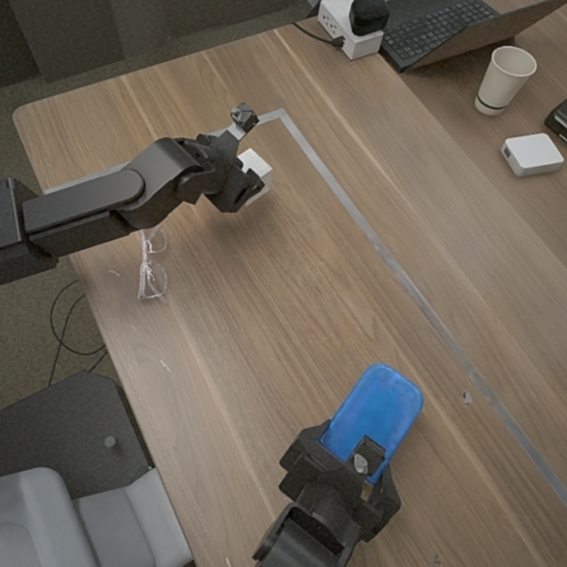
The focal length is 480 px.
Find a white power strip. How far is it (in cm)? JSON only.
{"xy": [339, 19], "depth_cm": 100.2}
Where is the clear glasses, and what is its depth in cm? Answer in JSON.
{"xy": [148, 288], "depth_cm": 73.9}
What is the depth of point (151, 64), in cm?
219.2
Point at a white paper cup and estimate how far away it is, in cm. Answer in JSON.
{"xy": [510, 65], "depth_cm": 99.0}
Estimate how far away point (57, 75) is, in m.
2.095
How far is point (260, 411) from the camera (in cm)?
69.4
